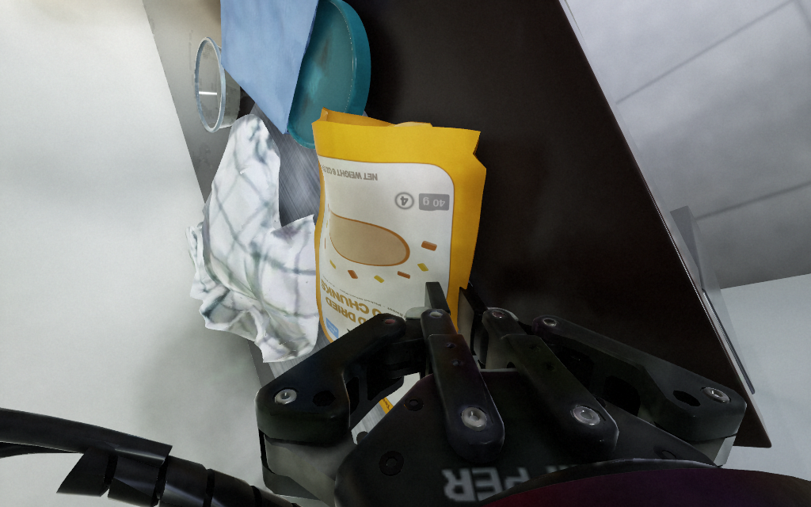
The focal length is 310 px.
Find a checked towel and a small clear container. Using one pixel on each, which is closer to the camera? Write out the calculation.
Checked towel: pixel (242, 217), depth ≈ 28.0 cm
Small clear container: pixel (215, 78), depth ≈ 38.2 cm
Comparison: 28.0 < 38.2
Closer: checked towel
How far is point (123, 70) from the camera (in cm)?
48.1
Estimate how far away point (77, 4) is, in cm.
46.8
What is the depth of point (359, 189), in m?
0.152
